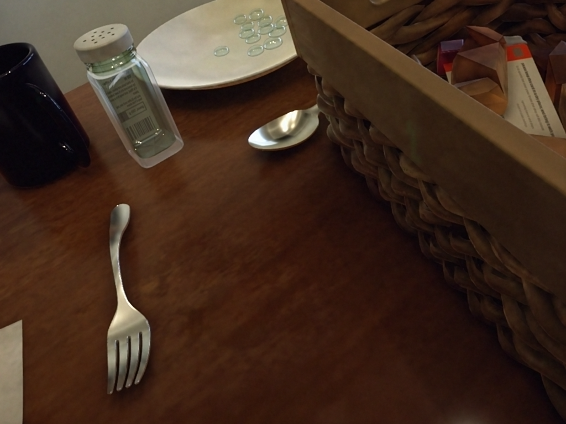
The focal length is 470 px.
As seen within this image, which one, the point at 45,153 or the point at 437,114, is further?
the point at 45,153

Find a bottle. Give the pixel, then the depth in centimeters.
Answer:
[127,95], 34.7 centimeters

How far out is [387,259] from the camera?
27.0 cm

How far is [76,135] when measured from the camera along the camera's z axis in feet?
1.188

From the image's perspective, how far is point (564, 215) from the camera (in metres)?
0.127

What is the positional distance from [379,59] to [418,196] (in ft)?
0.258

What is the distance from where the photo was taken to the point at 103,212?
1.185ft

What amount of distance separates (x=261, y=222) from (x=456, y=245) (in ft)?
0.455

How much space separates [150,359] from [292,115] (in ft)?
0.722

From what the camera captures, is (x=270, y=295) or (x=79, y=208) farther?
(x=79, y=208)

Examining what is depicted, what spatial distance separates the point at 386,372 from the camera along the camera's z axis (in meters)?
0.222

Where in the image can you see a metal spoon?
(275, 139)

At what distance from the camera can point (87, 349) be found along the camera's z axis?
27.0 cm

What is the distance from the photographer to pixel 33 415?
24.6 cm

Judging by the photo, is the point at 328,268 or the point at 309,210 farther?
the point at 309,210

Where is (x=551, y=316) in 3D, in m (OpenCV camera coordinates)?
(0.093, 0.036, 0.162)

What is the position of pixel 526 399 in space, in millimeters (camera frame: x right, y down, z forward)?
(105, 81, 201)

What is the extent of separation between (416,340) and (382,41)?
14.3 cm

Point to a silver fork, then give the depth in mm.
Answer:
(134, 326), 270 mm

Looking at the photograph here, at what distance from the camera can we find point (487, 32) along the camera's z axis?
0.301 m
